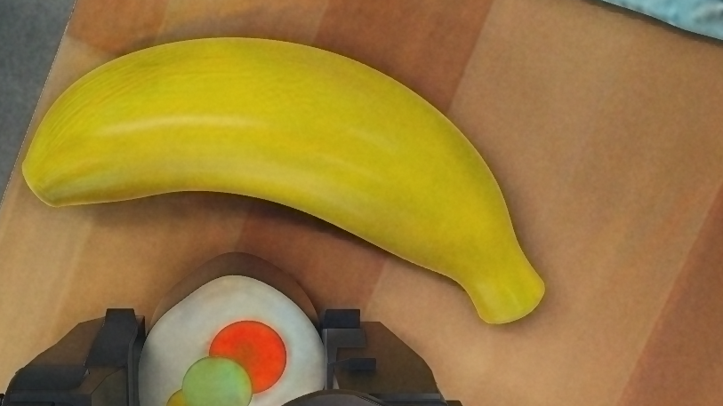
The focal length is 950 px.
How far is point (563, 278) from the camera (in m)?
0.200
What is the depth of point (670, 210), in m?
0.197
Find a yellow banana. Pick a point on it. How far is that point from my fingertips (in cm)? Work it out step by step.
Where the fingertips would meet: at (234, 369), depth ~ 19.3 cm
Yellow banana: at (386, 163), depth ~ 16.6 cm
Forward = object depth - fingertip depth = 16.6 - 19.3 = -2.7 cm
Right of the fingertips ~ 2.8 cm
Down from the fingertips ~ -4.0 cm
Distance = sqrt(forward**2 + right**2 + down**2) = sqrt((-2.7)**2 + 2.8**2 + (-4.0)**2) = 5.6 cm
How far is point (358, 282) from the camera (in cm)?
19.9
